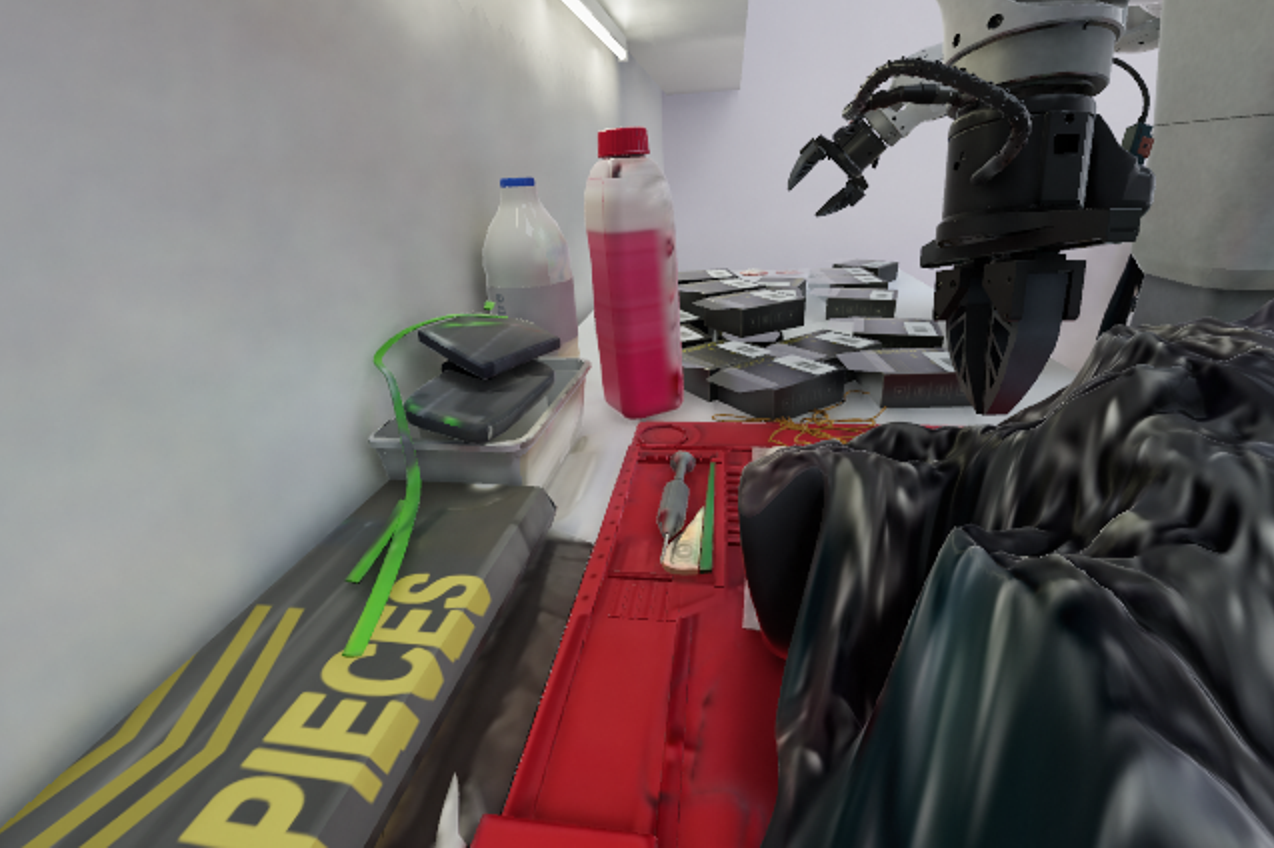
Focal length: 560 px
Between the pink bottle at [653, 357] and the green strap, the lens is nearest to the green strap.
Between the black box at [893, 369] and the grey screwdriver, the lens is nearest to the grey screwdriver.
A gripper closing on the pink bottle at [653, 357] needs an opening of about 7 cm.
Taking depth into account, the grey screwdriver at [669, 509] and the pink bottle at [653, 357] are 19 cm apart.
